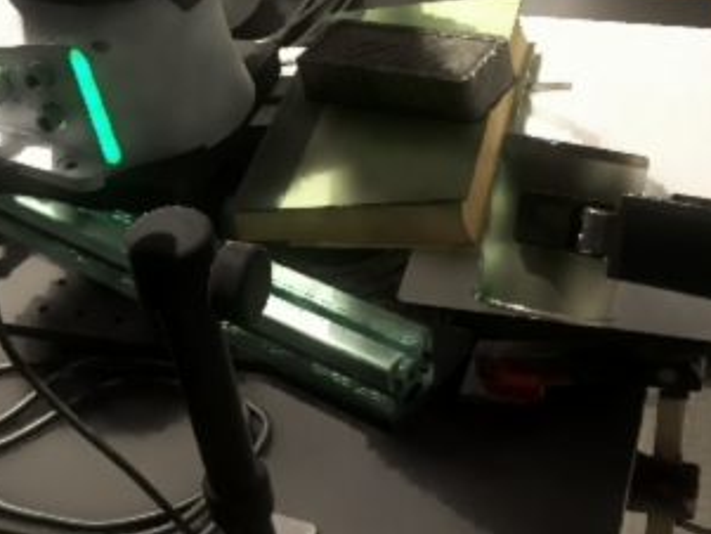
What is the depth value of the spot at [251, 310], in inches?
17.8in, roughly.
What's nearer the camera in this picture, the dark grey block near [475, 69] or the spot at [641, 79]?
That would be the dark grey block near [475, 69].
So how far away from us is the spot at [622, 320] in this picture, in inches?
About 26.1in from the camera.
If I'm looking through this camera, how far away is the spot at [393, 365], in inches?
That's 25.8in.
